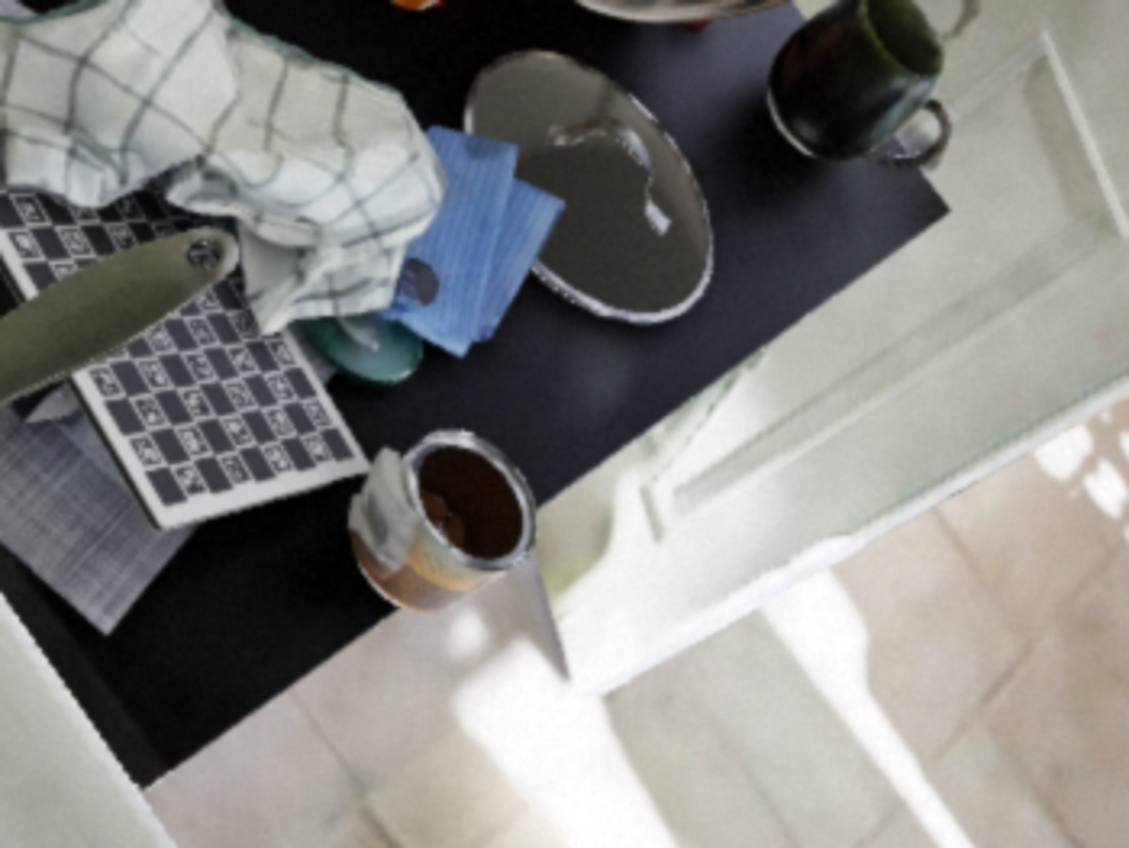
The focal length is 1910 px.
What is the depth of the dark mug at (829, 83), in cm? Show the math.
Actual size: about 12.2 cm
Opposite edges: (767, 83), (938, 83)
Size in the image = 938 - 767 = 171 px
Distance from the camera = focal length * actual size / size in the image = 1910 * 12.2 / 171 = 136.3 cm
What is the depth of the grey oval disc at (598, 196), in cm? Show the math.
Actual size: about 20.9 cm
Opposite edges: (528, 52), (660, 322)
Size in the image = sqrt((660 - 528)^2 + (322 - 52)^2) = 301 px
Distance from the camera = focal length * actual size / size in the image = 1910 * 20.9 / 301 = 132.6 cm
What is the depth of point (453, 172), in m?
1.17
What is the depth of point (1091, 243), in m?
1.58
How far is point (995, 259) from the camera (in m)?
1.65
